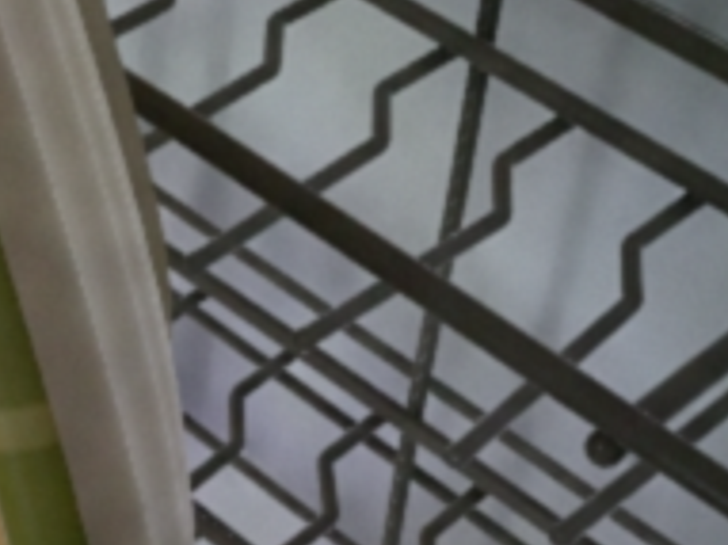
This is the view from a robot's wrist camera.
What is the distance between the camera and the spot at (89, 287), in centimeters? 12.2 centimetres
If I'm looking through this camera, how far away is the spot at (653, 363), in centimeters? 47.3 centimetres
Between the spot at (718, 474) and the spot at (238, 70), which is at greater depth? the spot at (238, 70)
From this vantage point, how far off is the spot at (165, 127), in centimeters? 27.5 centimetres
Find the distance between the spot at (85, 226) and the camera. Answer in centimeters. 12.5 centimetres
